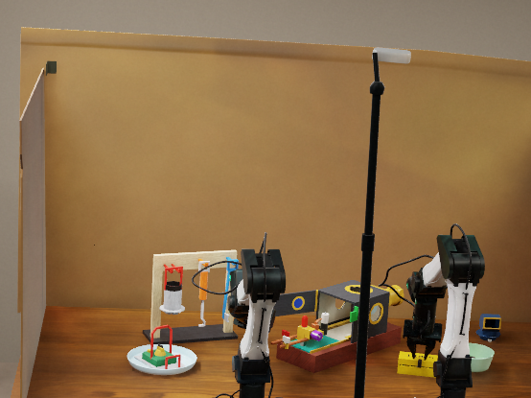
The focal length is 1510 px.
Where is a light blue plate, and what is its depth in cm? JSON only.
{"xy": [187, 357], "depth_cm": 406.8}
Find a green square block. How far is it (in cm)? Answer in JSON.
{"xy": [152, 357], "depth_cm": 399.4}
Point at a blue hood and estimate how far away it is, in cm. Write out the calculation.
Position in the image: (487, 329)
Endpoints: (488, 313), (488, 342)
Span in pixels = 342 - 313 = 29 px
True span ~ 8.3 cm
Depth = focal length * true span / span in pixels = 1510 * 8.3 / 29 = 432.2 cm
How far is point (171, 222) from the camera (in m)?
4.37
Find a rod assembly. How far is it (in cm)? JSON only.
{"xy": [305, 336], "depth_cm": 404.5}
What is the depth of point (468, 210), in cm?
442.2
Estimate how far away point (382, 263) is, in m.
4.45
